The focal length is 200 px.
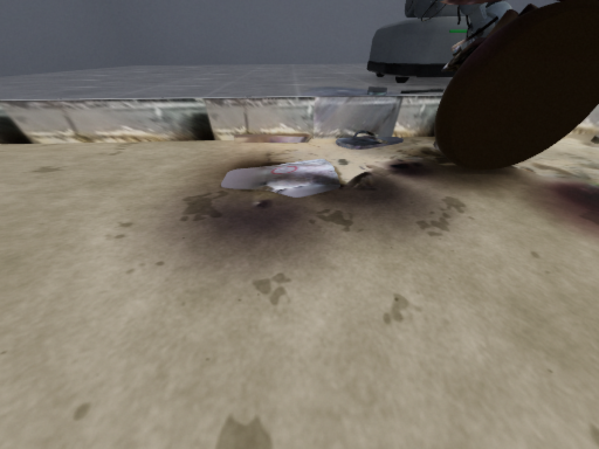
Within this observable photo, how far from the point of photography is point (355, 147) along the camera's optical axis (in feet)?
2.751

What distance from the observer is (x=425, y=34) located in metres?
0.926

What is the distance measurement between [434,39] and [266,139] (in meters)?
0.906

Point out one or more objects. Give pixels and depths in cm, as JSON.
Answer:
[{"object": "crumpled silvery packaging", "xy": [304, 173], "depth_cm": 64.4}]

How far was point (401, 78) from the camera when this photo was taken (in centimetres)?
108.8

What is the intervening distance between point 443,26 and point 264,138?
0.950 metres

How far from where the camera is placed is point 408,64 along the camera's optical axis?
1.004 meters

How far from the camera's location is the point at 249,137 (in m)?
0.888

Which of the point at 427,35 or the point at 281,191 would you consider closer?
the point at 281,191

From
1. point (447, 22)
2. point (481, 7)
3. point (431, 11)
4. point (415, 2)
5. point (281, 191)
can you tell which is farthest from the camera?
point (415, 2)

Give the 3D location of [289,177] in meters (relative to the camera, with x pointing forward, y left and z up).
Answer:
(0.628, 0.031, 0.147)

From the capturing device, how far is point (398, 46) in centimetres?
100.1

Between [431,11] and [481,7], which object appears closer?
[481,7]

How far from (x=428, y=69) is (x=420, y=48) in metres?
0.103

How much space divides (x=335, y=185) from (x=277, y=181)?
0.171 metres

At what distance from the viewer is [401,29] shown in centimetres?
97.1

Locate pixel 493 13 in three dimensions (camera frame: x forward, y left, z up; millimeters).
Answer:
(650, -622, 678)

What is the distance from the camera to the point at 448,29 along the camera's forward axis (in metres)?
0.914
